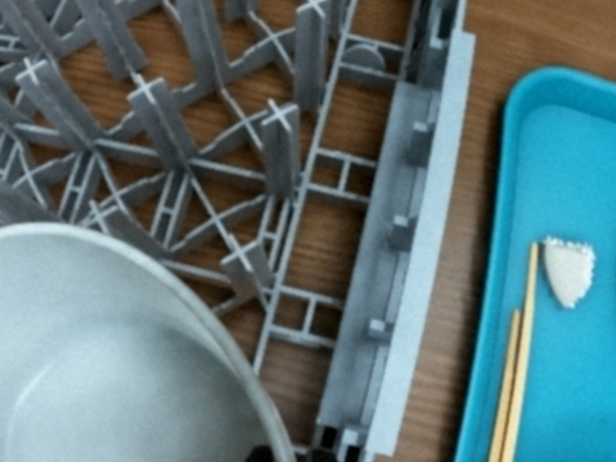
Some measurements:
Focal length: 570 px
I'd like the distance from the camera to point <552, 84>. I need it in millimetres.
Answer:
About 295 mm.
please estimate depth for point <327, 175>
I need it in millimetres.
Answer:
About 296 mm.
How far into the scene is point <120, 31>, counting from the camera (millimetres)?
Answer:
About 267 mm.
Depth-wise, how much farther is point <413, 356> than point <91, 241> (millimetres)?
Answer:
About 77 mm.
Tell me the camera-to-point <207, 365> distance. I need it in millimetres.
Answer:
About 135 mm.
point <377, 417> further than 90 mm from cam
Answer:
Yes.
